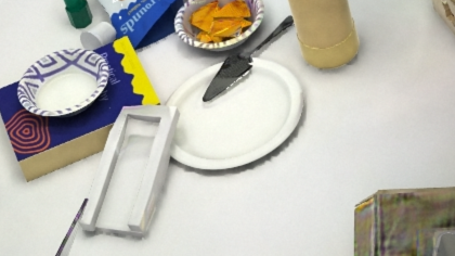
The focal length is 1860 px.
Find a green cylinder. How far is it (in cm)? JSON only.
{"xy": [81, 17], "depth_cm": 317.4}
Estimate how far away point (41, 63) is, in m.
3.032
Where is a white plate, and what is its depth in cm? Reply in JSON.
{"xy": [258, 103], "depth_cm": 294.5}
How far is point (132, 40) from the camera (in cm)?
310.9
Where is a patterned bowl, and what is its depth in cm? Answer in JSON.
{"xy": [76, 89], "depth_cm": 301.3}
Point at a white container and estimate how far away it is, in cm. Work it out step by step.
Position in the image: (128, 210)
Edge pixels: (100, 159), (164, 178)
Size in the image = sqrt((164 - 100)^2 + (178 - 159)^2) = 67 px
Real size ≈ 10.5 cm
Depth = focal length * real size / size in the image = 1860 * 10.5 / 67 = 291.5 cm
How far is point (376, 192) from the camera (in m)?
2.649
